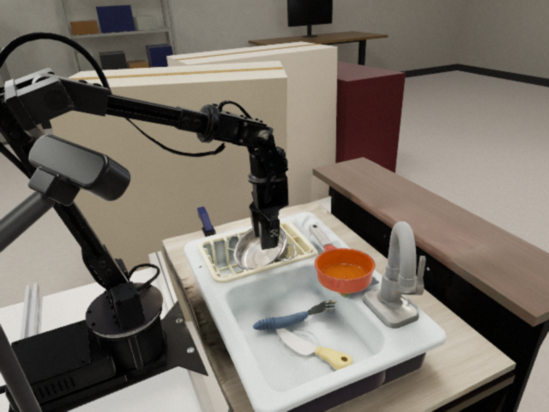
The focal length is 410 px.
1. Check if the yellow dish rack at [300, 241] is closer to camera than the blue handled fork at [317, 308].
no
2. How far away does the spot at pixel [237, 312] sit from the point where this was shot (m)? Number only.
0.654
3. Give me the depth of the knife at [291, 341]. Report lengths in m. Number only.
0.604
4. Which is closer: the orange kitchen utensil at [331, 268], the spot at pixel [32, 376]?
spot at pixel [32, 376]
